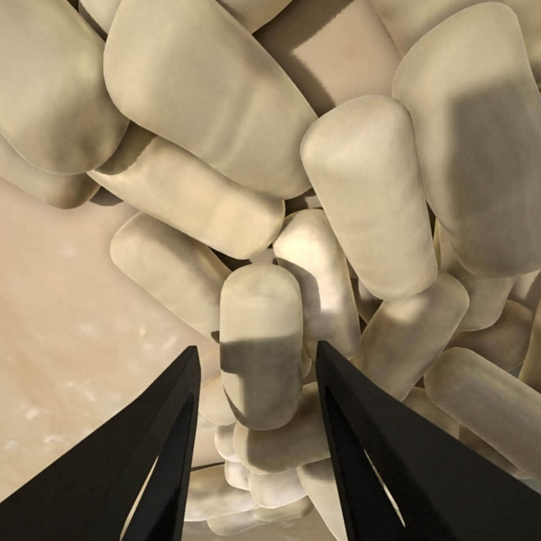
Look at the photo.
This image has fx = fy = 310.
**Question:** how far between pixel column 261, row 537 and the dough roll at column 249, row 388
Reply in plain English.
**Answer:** Just about 24.7 cm.

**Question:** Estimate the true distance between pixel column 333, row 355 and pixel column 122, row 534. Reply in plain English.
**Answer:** About 28.1 cm apart.

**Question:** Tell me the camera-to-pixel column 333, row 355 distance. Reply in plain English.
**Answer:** It's 9.3 cm away.

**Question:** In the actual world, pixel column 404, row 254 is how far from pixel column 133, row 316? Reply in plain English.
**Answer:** Estimated: 11.3 cm.

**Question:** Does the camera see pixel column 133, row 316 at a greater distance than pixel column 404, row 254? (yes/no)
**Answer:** yes

